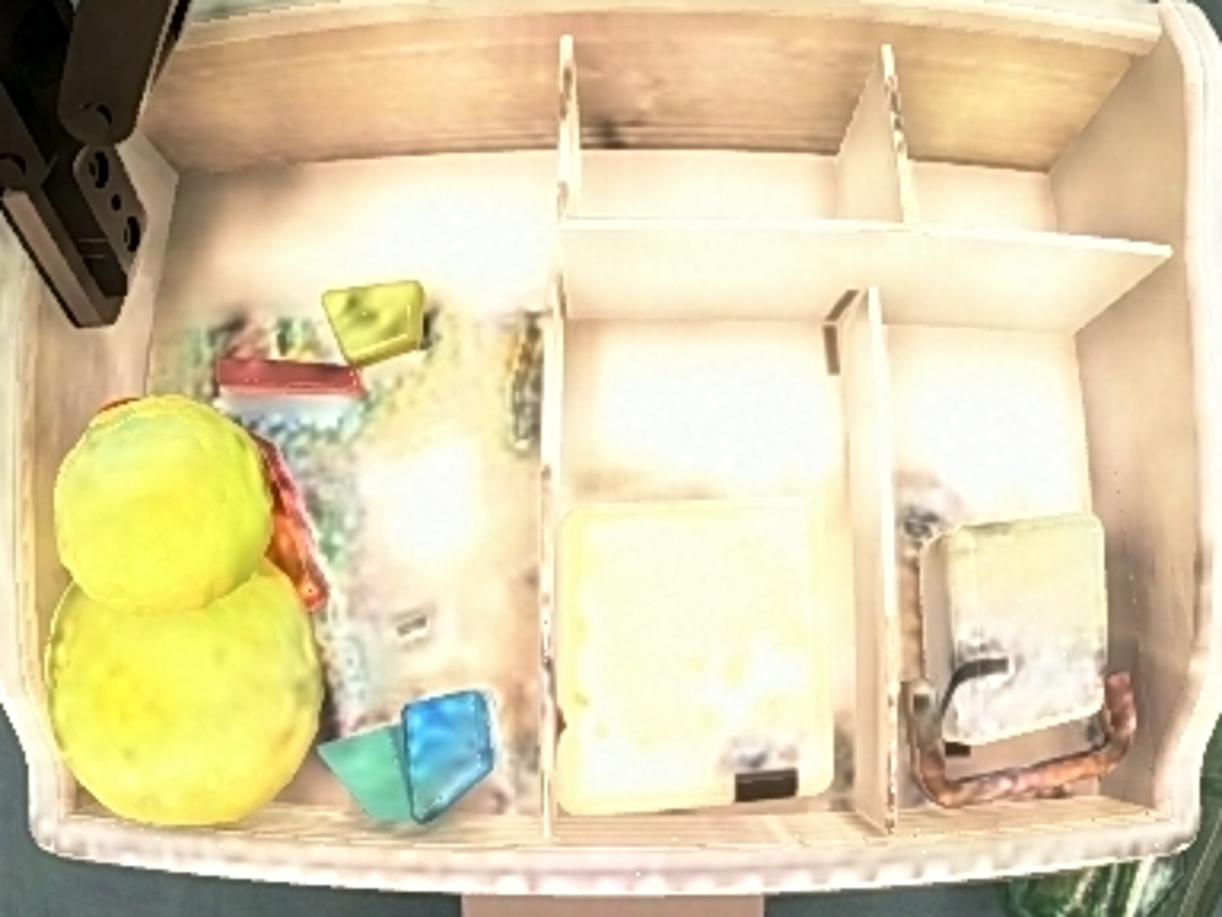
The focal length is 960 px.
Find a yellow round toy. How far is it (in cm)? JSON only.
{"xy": [160, 686], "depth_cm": 13.5}
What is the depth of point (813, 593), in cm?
16.1
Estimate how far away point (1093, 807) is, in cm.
16.2
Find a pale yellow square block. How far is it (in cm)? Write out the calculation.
Pixel: (663, 714)
Edges: (685, 500), (697, 805)
Size in pixels = sqrt((697 - 685)^2 + (805 - 500)^2) = 305 px
Physical size ≈ 5.1 cm
Depth = focal length * physical size / size in pixels = 960 * 5.1 / 305 = 16.1 cm
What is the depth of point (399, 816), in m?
0.161
